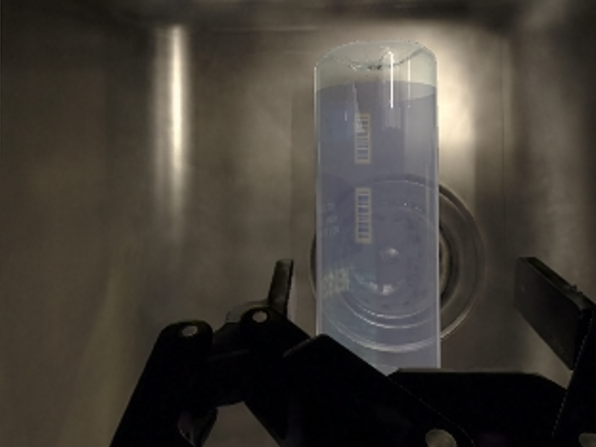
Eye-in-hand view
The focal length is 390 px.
So how much further back is the spot at pixel [217, 250] than the clear water bottle seen at [389, 139], then, in cm?

8.6

i need the depth for the spot at pixel [575, 58]
Report lengths in cm.

22.3

how far away is the spot at pixel [89, 45] from the camera in this shot
Report lengths in cm.

19.4

I'd like to know which is nearer the camera: the spot at pixel [273, 401] or the spot at pixel [129, 137].

spot at pixel [273, 401]

Find the depth of the spot at pixel [211, 442]. Report lengths in cm.

29.9

